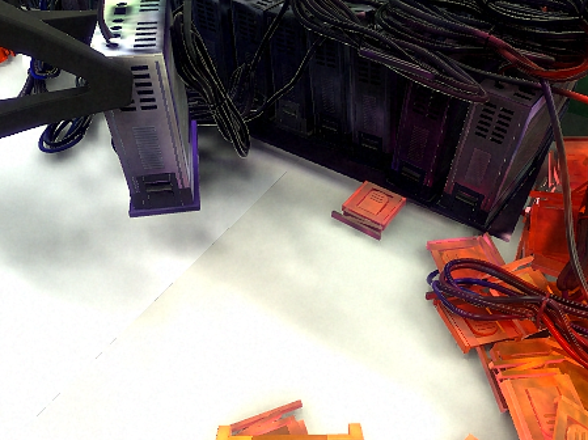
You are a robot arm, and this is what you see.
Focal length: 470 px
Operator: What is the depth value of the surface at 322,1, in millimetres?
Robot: ~244 mm
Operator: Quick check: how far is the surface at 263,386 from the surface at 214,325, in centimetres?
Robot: ~4.1 cm
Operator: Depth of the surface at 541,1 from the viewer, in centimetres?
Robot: ~21.5 cm
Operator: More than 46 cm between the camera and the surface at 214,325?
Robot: no
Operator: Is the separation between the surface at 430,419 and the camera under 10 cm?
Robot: no
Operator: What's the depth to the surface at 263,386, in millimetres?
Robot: ~206 mm
